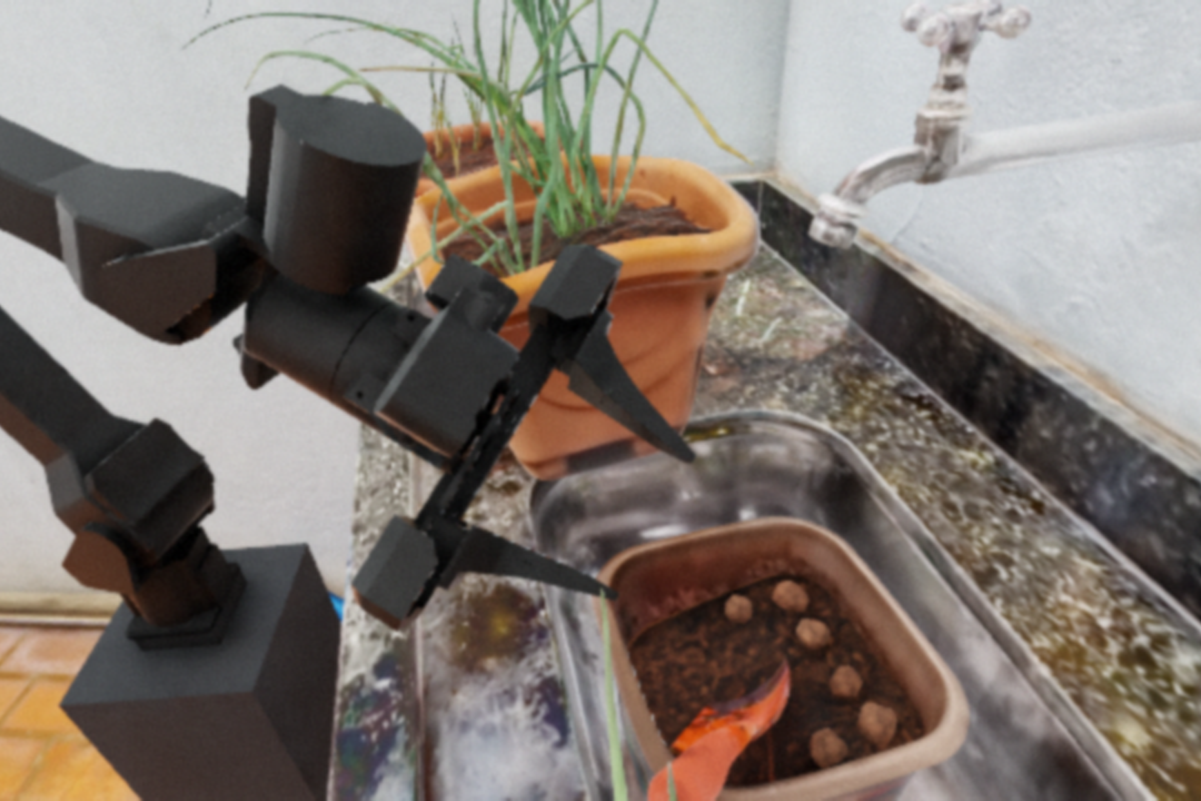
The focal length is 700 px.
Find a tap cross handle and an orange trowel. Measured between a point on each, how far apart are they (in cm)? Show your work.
Tap cross handle: at (968, 25), depth ≈ 29.7 cm
Orange trowel: at (703, 777), depth ≈ 30.2 cm
Offset across the image ≈ 34.2 cm
Depth offset = 30.2 - 29.7 = 0.5 cm
Straight-line distance = sqrt(offset across the image^2 + depth offset^2) = sqrt(34.2^2 + 0.5^2) = 34.2 cm
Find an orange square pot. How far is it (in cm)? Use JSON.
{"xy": [666, 303], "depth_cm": 51.1}
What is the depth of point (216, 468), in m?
1.426
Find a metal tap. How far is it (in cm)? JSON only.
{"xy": [910, 163], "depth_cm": 32.8}
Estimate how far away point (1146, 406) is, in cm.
48.4
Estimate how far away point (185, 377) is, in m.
1.300
